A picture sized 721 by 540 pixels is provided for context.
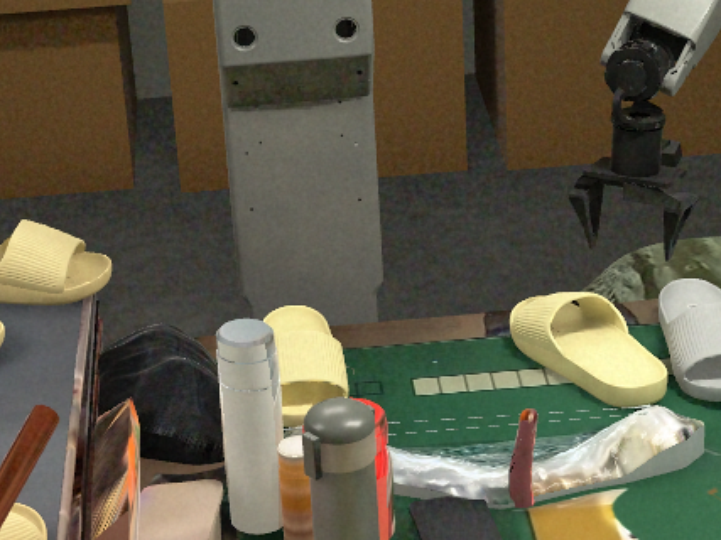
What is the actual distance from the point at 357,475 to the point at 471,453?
0.325 meters

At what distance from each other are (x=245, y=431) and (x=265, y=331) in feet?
0.352

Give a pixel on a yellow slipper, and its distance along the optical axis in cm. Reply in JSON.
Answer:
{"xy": [618, 375], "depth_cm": 248.1}

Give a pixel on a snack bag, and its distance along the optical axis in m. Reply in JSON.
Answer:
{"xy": [119, 503], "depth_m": 2.051}

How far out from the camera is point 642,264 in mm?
2948

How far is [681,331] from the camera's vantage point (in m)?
2.489

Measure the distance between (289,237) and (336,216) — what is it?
0.065m

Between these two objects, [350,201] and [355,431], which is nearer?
[355,431]

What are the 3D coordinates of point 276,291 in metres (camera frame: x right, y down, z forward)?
(-0.107, 0.027, 2.773)

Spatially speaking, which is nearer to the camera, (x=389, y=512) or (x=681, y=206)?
(x=389, y=512)

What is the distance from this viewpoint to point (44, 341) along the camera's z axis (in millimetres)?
2451

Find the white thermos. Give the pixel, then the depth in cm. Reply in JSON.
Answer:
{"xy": [250, 508], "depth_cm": 225.5}

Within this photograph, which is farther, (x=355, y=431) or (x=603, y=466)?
(x=603, y=466)

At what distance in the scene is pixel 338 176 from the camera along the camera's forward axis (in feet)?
8.889

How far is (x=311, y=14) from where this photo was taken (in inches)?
100.31

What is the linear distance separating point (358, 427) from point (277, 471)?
0.211 meters

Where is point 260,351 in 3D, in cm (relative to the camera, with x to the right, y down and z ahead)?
(-9.9, 8.2, 217.5)

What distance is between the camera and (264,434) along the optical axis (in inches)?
87.21

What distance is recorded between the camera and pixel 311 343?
8.148 ft

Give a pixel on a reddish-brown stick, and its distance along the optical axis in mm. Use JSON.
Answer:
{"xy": [515, 486], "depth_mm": 2275}

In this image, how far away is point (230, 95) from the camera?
8.623 feet
